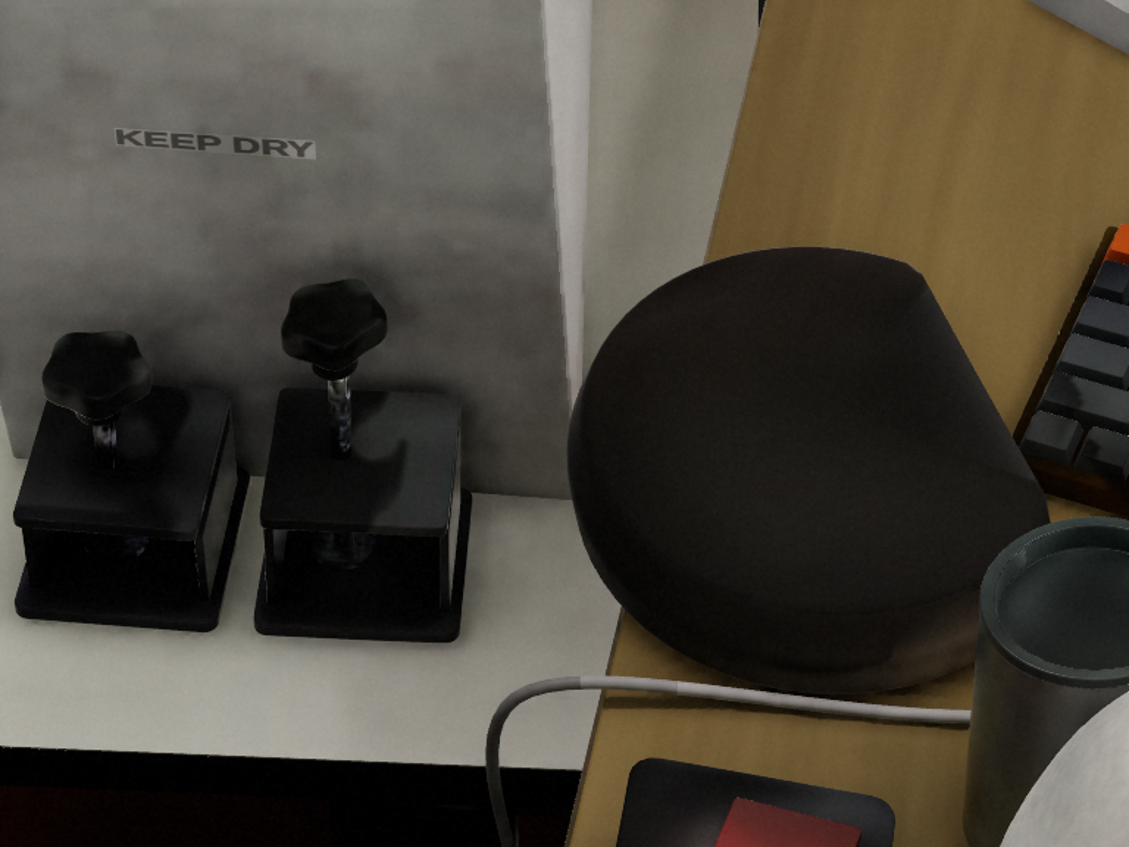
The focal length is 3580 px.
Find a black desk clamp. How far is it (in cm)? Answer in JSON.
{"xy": [338, 484], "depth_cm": 151.7}
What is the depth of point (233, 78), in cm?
143.2
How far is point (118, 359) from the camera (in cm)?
149.7
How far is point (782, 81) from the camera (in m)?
1.629
